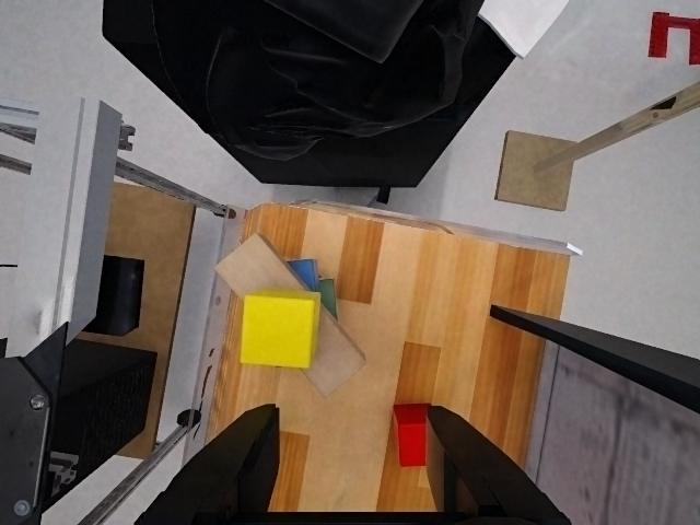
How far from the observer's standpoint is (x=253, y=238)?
0.15 metres

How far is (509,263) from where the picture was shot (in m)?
0.23

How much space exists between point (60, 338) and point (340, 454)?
212 mm

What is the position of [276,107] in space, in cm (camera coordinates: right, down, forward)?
(-7.5, -15.7, 29.9)

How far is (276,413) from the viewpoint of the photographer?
3.98 inches

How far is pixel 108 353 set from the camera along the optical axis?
0.54 meters

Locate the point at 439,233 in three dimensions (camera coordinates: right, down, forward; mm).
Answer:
(69, -22, 228)

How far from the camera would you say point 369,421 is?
0.23 meters

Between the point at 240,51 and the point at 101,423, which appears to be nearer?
the point at 240,51

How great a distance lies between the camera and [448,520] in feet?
0.22

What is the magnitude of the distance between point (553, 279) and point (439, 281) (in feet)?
0.29

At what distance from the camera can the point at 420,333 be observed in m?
0.23

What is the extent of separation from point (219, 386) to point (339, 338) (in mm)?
132

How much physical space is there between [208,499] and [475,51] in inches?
14.22

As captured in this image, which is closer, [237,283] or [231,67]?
[237,283]

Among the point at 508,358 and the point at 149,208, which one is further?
the point at 149,208

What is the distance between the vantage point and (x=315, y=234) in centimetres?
22.7
